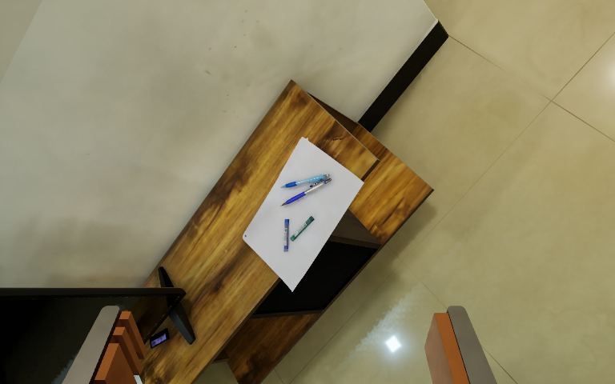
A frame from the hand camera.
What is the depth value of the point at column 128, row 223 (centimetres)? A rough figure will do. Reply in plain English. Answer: The camera is 112 centimeters from the point at column 128, row 223.
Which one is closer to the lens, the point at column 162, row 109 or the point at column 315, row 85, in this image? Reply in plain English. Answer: Looks like the point at column 162, row 109.
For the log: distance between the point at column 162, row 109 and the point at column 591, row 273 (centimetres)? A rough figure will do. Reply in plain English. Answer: My estimate is 107 centimeters.
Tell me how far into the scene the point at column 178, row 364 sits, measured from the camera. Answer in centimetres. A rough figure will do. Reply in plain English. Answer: Looks like 116 centimeters.
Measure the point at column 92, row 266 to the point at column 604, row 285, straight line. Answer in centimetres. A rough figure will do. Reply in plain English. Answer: Approximately 127 centimeters.
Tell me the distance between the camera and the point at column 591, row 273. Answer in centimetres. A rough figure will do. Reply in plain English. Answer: The depth is 104 centimeters.
